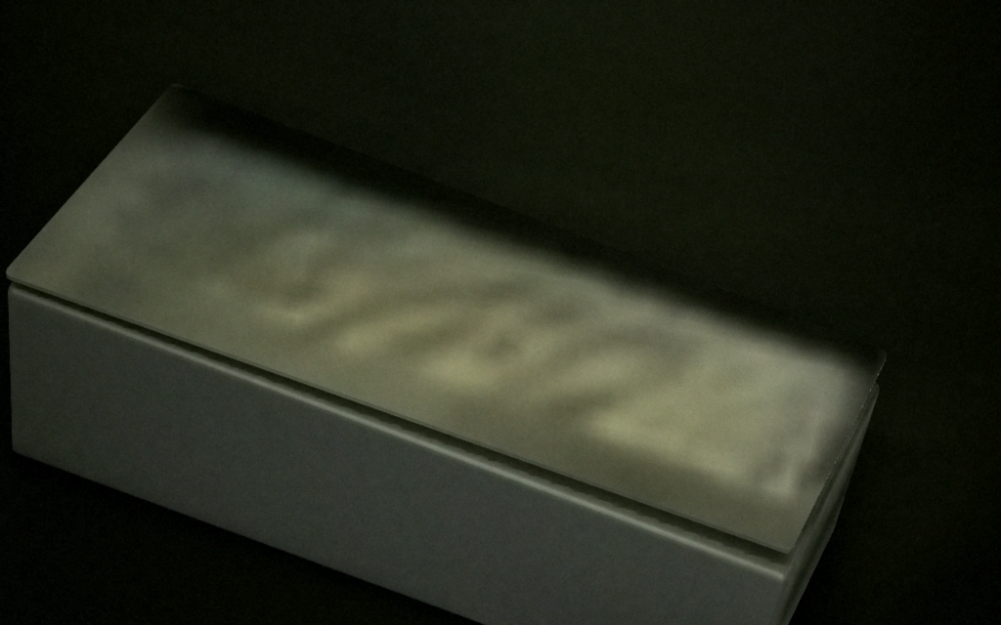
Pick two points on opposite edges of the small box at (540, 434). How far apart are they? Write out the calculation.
True size: about 12.7 cm
Endpoints: (29, 243), (827, 542)
Apparent size = sqrt((827 - 29)^2 + (542 - 243)^2) = 852 px
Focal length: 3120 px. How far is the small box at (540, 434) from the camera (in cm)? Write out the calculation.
Distance from the camera = focal length * true size / apparent size = 3120 * 12.7 / 852 = 46.5 cm
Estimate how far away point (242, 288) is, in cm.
46.6
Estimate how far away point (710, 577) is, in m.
0.450
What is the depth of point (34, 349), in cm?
47.7
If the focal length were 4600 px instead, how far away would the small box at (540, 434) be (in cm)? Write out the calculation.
Distance from the camera = focal length * true size / apparent size = 4600 * 12.7 / 852 = 68.6 cm
